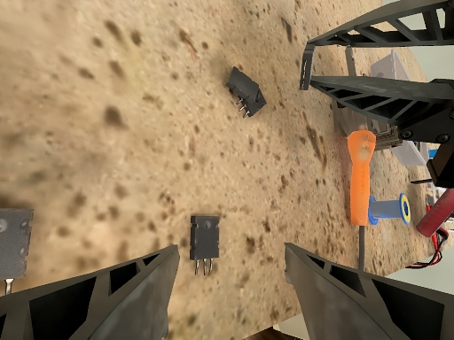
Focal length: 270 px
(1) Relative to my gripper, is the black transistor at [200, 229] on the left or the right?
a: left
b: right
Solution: a
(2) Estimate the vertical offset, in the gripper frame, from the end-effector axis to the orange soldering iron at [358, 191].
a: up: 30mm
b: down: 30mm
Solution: b
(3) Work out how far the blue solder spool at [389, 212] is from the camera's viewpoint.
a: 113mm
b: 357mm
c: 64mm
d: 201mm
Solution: b
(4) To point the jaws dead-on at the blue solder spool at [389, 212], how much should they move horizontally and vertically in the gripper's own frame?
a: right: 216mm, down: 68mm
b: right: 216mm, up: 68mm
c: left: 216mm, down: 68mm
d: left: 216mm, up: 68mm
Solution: a
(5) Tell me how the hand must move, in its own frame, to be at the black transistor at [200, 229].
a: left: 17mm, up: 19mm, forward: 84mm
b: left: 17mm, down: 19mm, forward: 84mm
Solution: b
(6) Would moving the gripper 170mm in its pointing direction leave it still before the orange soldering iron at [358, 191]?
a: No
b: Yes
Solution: b
